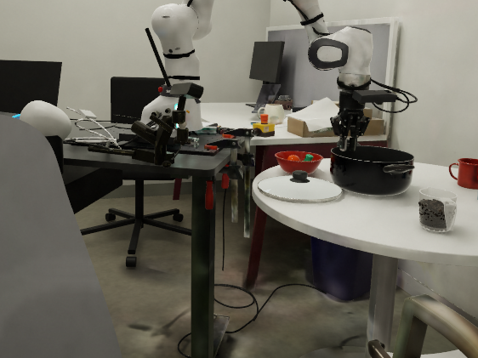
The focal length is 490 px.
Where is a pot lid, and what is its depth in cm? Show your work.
Location: (304, 184)
Edges: (257, 183), (342, 190)
Size in pixels = sqrt((342 - 257)^2 + (190 - 183)^2) = 85 px
Real size: about 24.4 cm
Depth = focal length * real size / size in pixels = 490 * 24.4 / 85 = 140.7 cm
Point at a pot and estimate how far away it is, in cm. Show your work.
Location: (384, 173)
Edges: (330, 161), (412, 178)
Size in pixels = sqrt((412 - 330)^2 + (178 - 161)^2) = 84 px
Real size: about 23.7 cm
Depth = focal length * real size / size in pixels = 490 * 23.7 / 84 = 138.2 cm
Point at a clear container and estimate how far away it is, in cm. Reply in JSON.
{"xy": [430, 201], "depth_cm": 111.8}
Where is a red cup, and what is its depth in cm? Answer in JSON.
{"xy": [470, 174], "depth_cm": 149.9}
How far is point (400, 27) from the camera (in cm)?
241.3
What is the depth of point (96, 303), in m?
0.62
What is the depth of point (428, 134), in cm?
225.0
